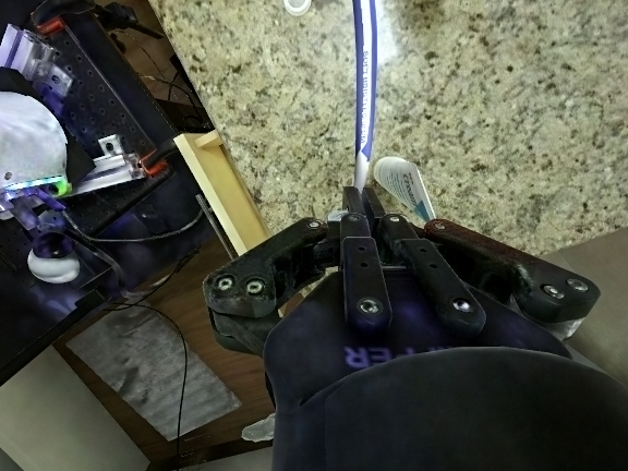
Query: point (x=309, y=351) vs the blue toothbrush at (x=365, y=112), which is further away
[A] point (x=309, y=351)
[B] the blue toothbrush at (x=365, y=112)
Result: B
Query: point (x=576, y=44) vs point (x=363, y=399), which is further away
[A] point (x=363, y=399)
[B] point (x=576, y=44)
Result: B
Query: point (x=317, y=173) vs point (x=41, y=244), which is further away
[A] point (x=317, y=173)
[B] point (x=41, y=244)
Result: B
